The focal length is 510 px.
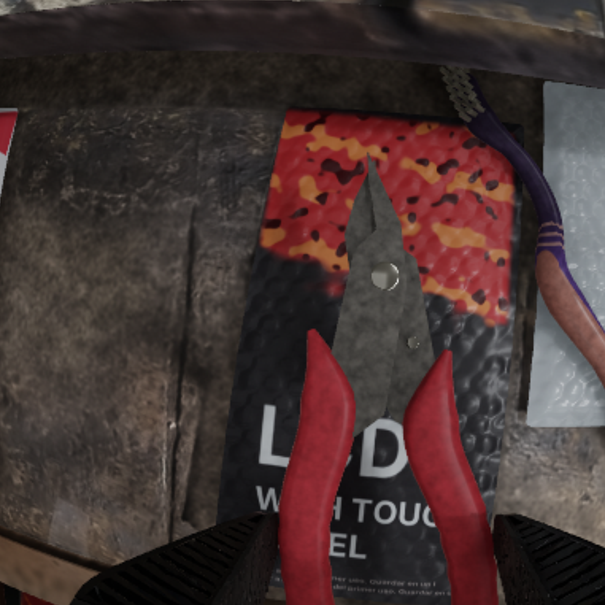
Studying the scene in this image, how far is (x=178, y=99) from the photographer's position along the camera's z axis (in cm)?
19.3

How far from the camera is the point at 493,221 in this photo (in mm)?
169

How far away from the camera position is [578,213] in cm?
16.3

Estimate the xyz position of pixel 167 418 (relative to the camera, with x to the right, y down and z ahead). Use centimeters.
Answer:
(-5.0, 4.3, 18.0)

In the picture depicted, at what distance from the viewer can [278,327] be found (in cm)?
17.4

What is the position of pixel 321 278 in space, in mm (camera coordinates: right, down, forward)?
(7, -8, 174)

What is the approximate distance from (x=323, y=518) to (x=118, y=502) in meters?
0.102

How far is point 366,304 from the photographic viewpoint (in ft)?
0.400

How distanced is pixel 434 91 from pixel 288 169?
0.215ft

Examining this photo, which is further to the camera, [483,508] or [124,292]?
[124,292]

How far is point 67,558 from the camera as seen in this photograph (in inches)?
6.88

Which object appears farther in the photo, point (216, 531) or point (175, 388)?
point (175, 388)

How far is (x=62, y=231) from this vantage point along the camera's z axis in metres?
0.193

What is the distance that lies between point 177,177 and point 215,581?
5.74 inches

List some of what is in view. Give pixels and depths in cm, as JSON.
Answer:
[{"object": "red handled flush cutters", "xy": [388, 350], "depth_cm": 12.0}]

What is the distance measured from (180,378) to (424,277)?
94mm

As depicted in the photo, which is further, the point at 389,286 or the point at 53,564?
the point at 53,564

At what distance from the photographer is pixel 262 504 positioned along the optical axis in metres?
0.169
